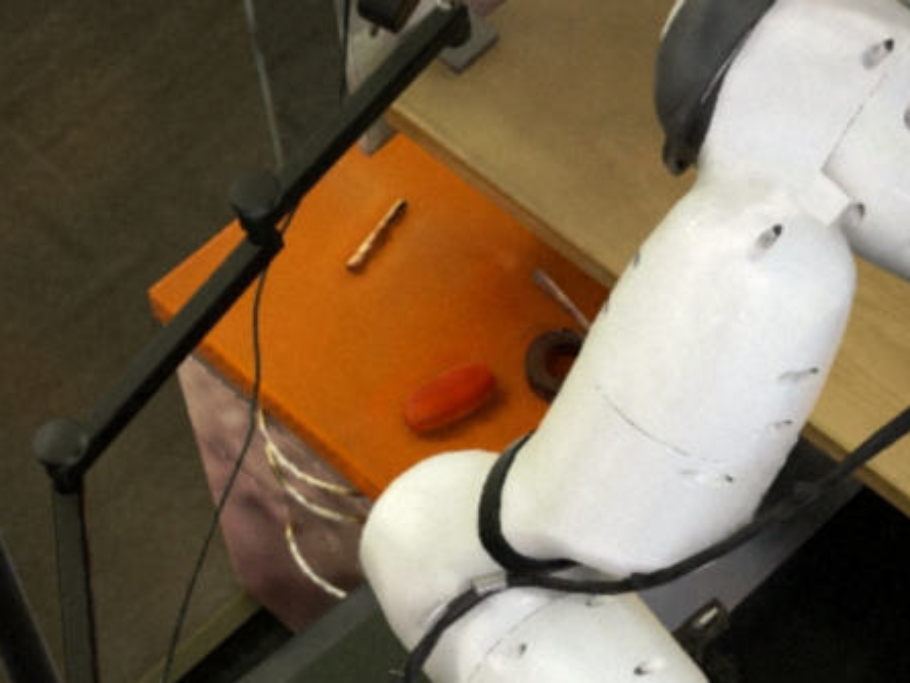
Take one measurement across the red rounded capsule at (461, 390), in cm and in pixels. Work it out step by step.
Real span ~ 8.6 cm
Endpoints: (403, 420), (494, 374)
Span in the image = sqrt((494 - 403)**2 + (420 - 374)**2) = 102 px
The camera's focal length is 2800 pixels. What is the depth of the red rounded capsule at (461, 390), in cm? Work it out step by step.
Depth = focal length * real span / span in the image = 2800 * 8.6 / 102 = 236.1 cm
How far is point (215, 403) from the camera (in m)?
2.538
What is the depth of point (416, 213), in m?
2.468
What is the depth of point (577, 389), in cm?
131.3
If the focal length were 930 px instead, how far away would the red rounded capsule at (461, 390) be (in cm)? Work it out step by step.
Depth = focal length * real span / span in the image = 930 * 8.6 / 102 = 78.4 cm
